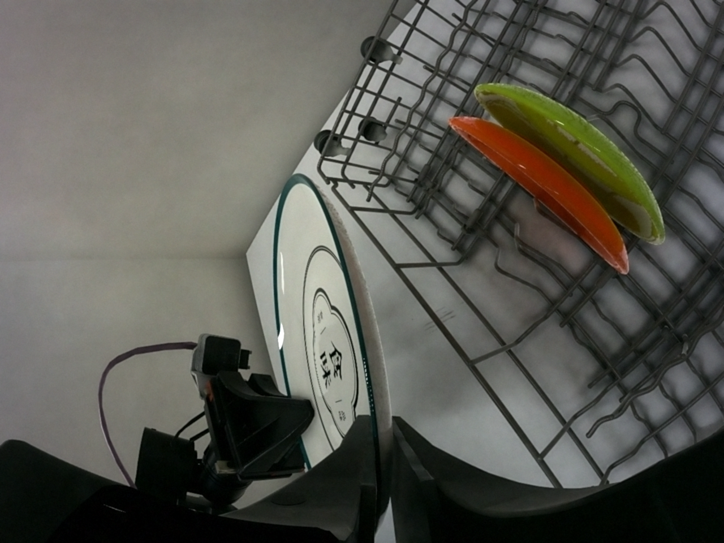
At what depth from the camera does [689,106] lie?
149 mm

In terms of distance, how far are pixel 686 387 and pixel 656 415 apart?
0.112 ft

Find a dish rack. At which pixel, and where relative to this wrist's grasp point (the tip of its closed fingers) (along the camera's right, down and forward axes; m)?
[371,45], offset (0.003, -0.278, 0.178)

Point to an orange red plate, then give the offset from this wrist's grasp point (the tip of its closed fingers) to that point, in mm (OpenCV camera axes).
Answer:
[559, 185], offset (81, -88, 18)

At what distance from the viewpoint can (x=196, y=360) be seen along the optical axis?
31.1cm

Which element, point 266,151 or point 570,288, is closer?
point 570,288

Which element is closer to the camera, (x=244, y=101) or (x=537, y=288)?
(x=537, y=288)

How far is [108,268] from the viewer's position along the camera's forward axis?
606 mm

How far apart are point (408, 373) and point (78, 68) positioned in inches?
22.89

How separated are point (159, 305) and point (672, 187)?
832mm

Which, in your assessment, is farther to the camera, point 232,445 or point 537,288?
point 537,288

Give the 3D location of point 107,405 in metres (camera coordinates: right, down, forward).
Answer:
(-0.481, 0.254, 0.476)

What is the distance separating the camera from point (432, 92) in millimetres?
345

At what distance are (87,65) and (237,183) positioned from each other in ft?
1.17

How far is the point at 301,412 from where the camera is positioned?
213mm

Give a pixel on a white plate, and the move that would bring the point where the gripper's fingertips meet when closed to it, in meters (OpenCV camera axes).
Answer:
(324, 372), offset (-0.027, 0.005, 0.065)

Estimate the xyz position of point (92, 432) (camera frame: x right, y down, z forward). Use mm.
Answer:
(-496, 297, 431)

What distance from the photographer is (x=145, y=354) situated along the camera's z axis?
57.4 cm

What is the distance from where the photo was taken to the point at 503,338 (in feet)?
0.98

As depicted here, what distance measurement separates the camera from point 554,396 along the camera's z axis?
254 mm
